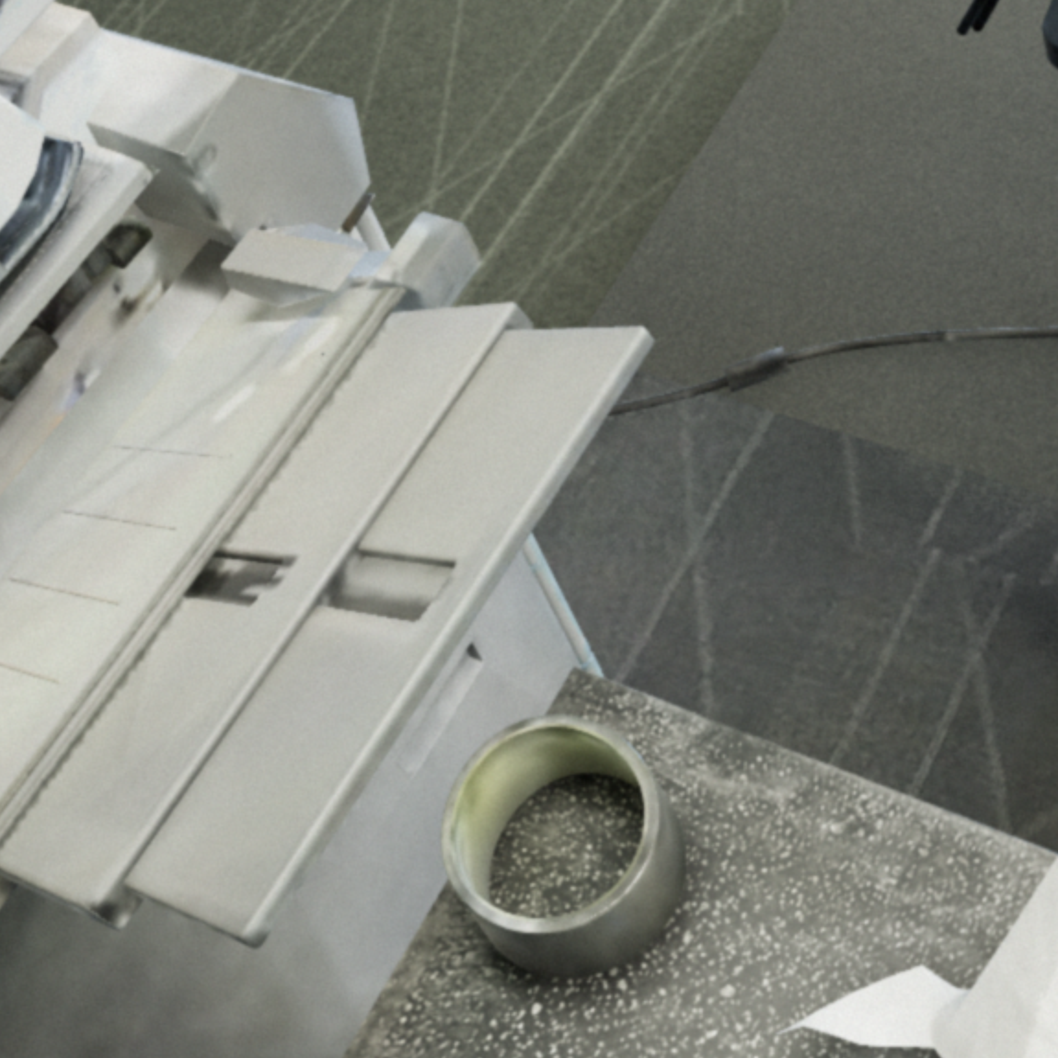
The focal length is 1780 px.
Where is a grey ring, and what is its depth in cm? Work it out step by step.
Pixel: (468, 862)
Opposite edges: (490, 737), (636, 956)
Span in the image = √((636 - 490)² + (956 - 737)²) = 263 px
Real span ≈ 9.7 cm
Depth = focal length × real span / span in the image = 1780 × 9.7 / 263 = 65.7 cm
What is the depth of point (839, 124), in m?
2.104
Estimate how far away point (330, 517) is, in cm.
78.5
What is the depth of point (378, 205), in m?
2.177
